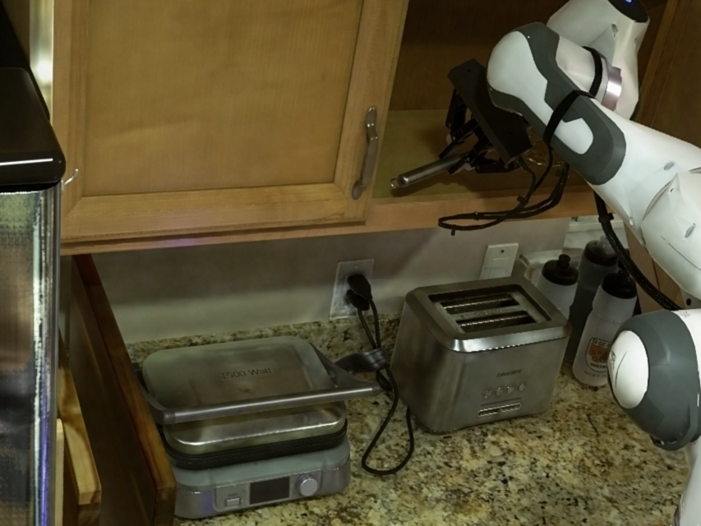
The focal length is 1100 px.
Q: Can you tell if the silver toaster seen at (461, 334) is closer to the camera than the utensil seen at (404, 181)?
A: no
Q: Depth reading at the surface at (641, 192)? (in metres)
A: approx. 1.03 m
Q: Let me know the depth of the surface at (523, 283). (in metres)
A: approx. 1.97 m
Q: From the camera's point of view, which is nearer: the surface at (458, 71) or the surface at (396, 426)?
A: the surface at (458, 71)
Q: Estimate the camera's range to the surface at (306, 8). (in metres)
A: approx. 1.26 m
